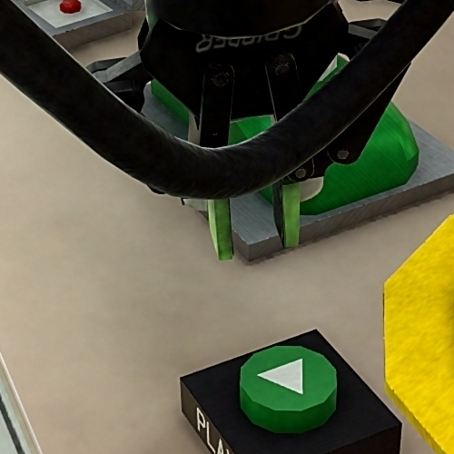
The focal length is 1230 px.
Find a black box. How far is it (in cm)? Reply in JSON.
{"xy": [301, 416], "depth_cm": 55.0}
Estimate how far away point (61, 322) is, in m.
0.666
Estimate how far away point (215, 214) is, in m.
0.539
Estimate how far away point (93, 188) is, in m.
0.775
